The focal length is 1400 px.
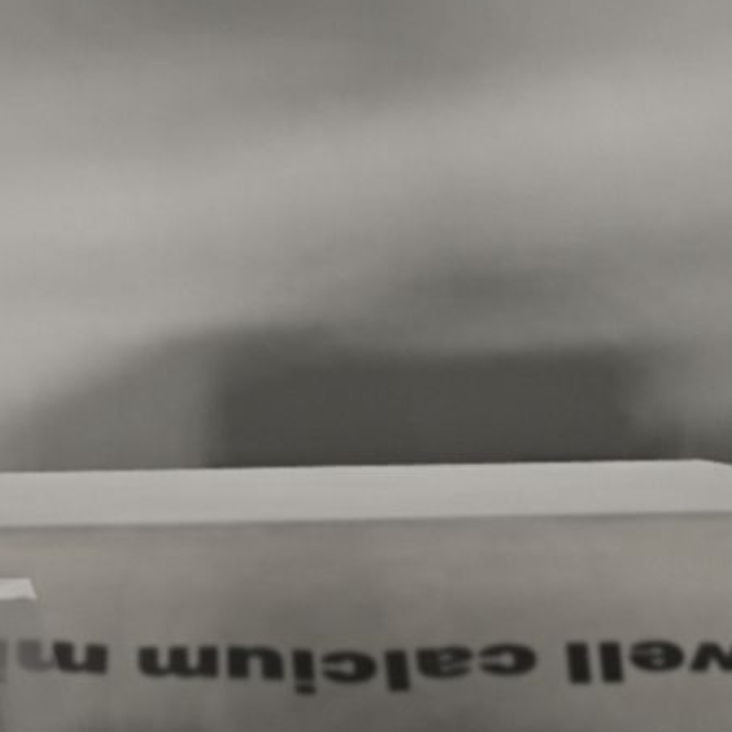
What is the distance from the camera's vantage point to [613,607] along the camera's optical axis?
0.242 ft

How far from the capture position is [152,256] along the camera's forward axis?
144mm

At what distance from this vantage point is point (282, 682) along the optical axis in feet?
0.237

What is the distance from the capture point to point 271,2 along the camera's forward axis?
144 millimetres

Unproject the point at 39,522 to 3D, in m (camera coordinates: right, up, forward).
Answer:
(-0.017, -0.008, 0.075)

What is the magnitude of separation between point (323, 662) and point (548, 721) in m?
0.012

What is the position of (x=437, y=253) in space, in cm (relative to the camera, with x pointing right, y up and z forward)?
(0.7, 1.2, 14.3)

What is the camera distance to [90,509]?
0.267ft

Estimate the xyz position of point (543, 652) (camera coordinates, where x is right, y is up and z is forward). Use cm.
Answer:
(0.9, -1.5, 7.3)

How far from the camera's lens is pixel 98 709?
72 mm

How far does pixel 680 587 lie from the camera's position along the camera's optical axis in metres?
0.074

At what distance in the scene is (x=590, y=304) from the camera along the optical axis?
14.3cm

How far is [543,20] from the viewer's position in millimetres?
144
